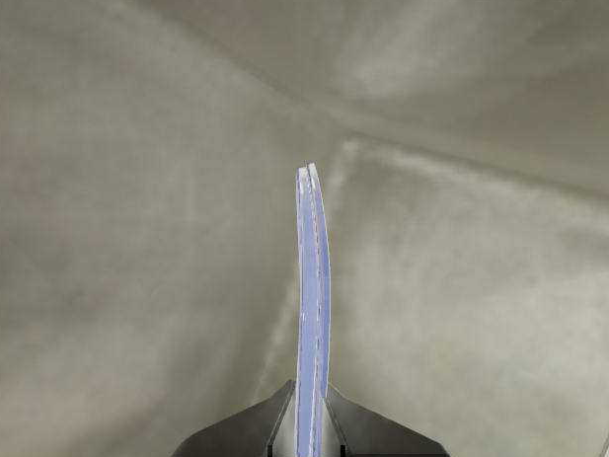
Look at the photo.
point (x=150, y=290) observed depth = 10.8 in
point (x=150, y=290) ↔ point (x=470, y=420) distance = 8.0 in
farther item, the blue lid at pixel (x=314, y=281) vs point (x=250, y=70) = point (x=250, y=70)
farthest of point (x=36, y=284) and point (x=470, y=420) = point (x=470, y=420)
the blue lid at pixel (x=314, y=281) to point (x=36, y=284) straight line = 4.8 in
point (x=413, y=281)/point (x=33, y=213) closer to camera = point (x=33, y=213)
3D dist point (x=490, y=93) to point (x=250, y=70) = 4.9 in
